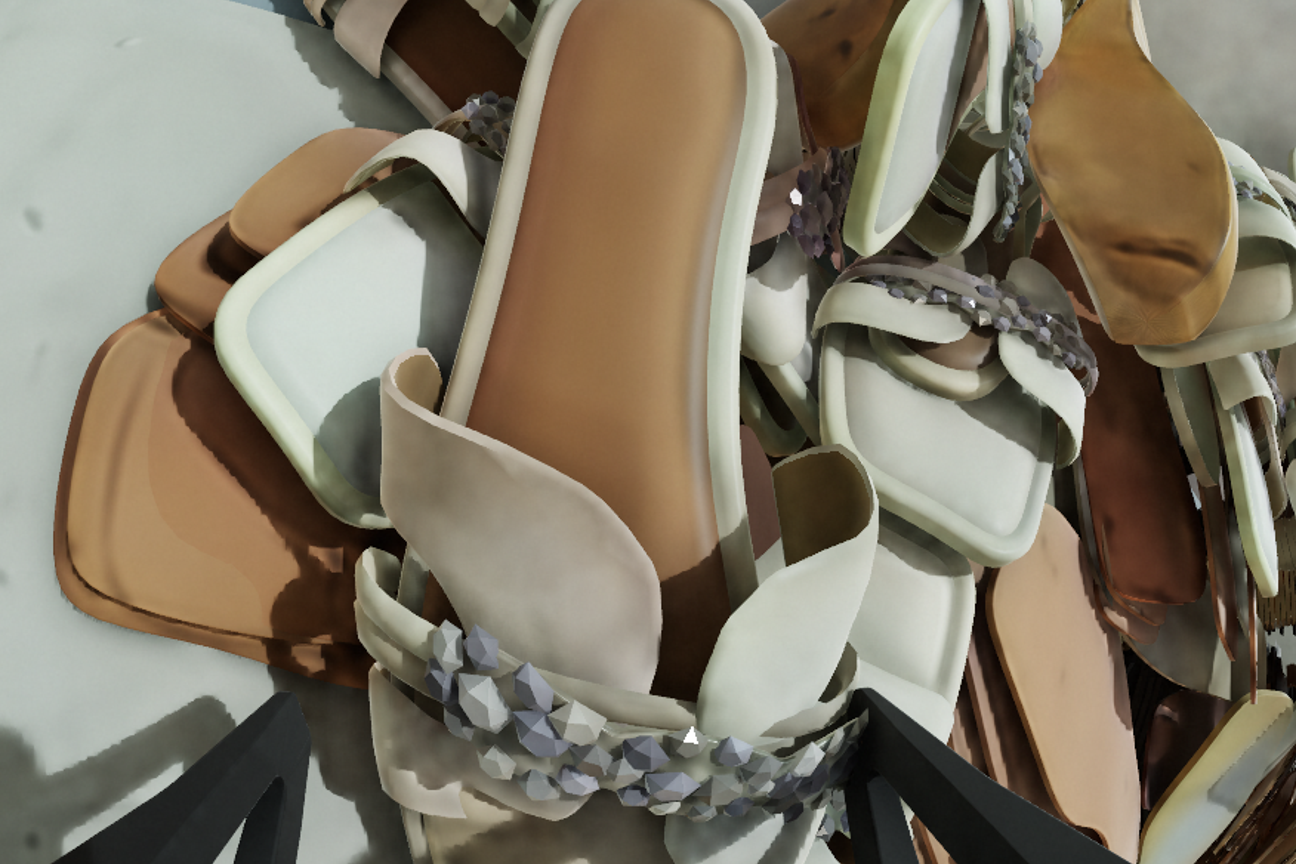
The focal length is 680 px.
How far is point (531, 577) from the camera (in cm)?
10.5
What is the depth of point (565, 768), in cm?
10.2
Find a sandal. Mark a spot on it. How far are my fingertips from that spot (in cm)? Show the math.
Where the fingertips would meet: at (578, 723), depth ~ 11.4 cm
Sandal: at (573, 435), depth ~ 12.8 cm
Ahead = object depth - fingertip depth = 12.8 - 11.4 = 1.4 cm
Right of the fingertips ~ -0.1 cm
Down from the fingertips ~ -5.1 cm
Total distance = sqrt(ahead**2 + right**2 + down**2) = sqrt(1.4**2 + (-0.1)**2 + (-5.1)**2) = 5.3 cm
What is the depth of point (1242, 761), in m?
0.193
